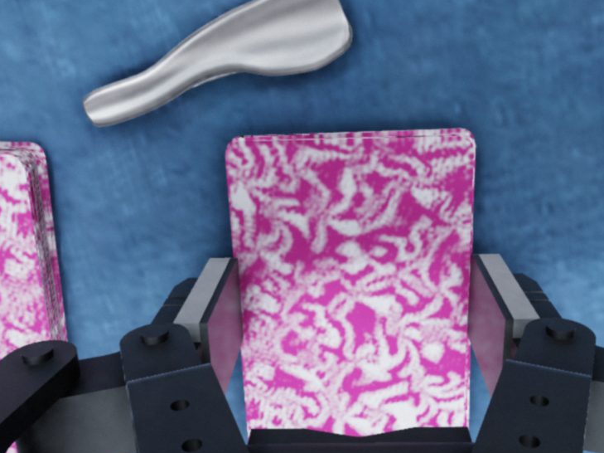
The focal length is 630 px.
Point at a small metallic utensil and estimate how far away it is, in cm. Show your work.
Pixel: (224, 48)
Edges: (88, 117), (342, 9)
Size in the image = √((342 - 88)² + (117 - 9)²) = 276 px
True size ≈ 6.2 cm
Depth = focal length × true size / size in the image = 630 × 6.2 / 276 = 14.2 cm
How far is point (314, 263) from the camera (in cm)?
15.3
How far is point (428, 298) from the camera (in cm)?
15.6
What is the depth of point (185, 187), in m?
0.155
